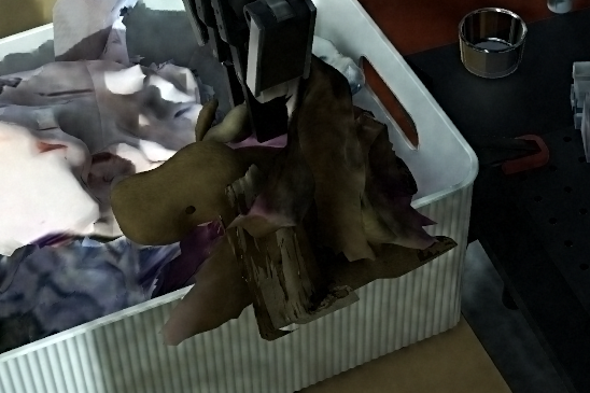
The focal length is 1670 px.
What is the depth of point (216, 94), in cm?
133.9
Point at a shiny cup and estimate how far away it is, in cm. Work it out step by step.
Location: (505, 36)
Edges: (493, 7), (493, 78)
Apparent size = 78 - 7 = 71 px
Real size ≈ 6.3 cm
Depth = focal length * real size / apparent size = 1670 * 6.3 / 71 = 148.2 cm
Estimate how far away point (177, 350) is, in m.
1.077
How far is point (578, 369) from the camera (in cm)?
116.2
